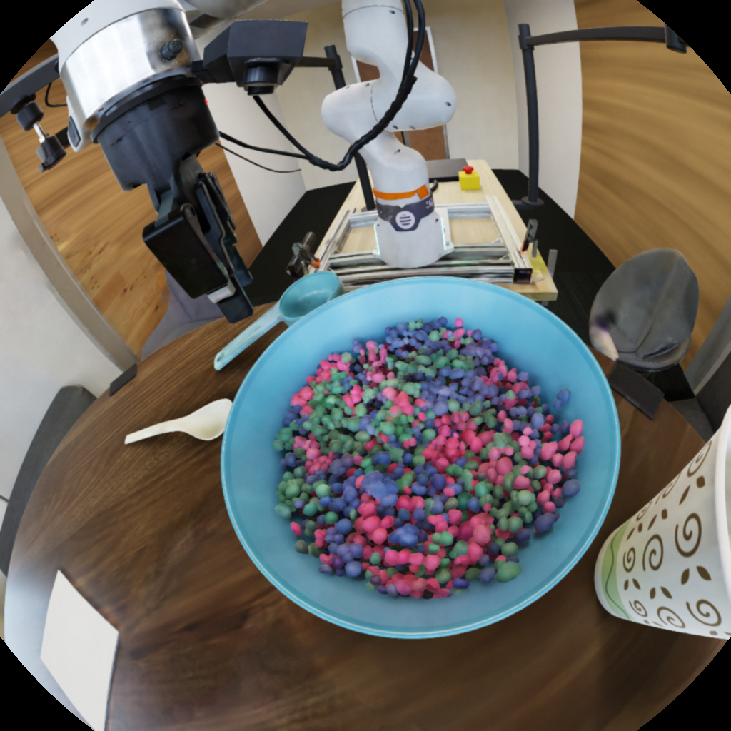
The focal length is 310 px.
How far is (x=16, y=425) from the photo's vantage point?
2.352 feet

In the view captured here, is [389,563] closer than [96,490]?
Yes

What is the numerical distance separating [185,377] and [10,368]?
54.94 inches

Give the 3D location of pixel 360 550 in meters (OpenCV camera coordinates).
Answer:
(-0.002, 0.073, 0.109)

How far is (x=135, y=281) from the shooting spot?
1.48 metres

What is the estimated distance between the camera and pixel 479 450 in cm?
13.8

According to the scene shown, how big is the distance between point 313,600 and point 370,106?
60.0 cm

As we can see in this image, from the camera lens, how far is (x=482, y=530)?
9.9 cm

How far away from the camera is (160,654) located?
0.11m

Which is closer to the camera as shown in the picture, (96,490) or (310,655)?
(310,655)

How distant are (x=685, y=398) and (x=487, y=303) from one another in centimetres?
187.7

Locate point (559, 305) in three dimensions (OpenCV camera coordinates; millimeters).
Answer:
(1195, -368, 1658)

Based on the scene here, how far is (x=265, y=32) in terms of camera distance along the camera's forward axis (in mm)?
80

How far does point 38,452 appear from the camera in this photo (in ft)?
2.33

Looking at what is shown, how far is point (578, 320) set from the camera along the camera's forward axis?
1.55m

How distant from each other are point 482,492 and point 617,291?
1.24 meters

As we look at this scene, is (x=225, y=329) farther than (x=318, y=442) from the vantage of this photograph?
Yes
